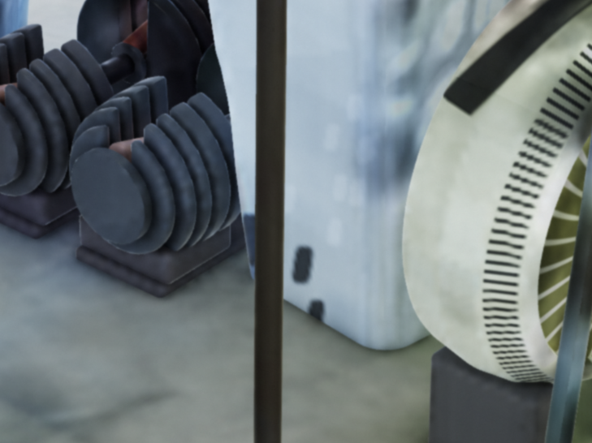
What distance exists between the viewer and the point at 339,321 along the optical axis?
3427 mm

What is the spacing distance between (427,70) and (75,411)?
574mm

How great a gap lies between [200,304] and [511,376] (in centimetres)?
54.0

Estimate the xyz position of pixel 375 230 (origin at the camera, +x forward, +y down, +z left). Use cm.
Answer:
(329.5, 1.1, -9.3)

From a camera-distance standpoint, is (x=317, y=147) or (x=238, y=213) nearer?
(x=317, y=147)

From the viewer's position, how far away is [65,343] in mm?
3413

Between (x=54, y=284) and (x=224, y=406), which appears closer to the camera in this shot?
(x=224, y=406)

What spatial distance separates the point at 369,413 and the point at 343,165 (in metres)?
0.292

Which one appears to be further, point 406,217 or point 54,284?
point 54,284

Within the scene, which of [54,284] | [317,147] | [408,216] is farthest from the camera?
[54,284]

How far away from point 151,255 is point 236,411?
0.288 metres

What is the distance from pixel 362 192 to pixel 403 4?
26.7cm

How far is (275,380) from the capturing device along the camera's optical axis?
276.9cm

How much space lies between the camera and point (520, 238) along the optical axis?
9.606ft

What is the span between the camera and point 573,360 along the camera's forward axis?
2.986 meters

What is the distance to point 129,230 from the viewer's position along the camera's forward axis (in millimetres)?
3460

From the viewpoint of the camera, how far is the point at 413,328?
3.404m

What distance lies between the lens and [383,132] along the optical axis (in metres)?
3.207

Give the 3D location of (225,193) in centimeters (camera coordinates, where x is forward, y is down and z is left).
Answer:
(347.1, -3.4, 8.7)

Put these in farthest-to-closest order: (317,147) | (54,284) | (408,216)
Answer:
1. (54,284)
2. (317,147)
3. (408,216)

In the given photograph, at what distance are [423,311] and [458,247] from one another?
0.132 metres

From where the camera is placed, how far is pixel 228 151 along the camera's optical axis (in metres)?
3.467

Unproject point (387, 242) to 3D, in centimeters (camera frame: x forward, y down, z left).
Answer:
(330.4, 2.4, -10.7)
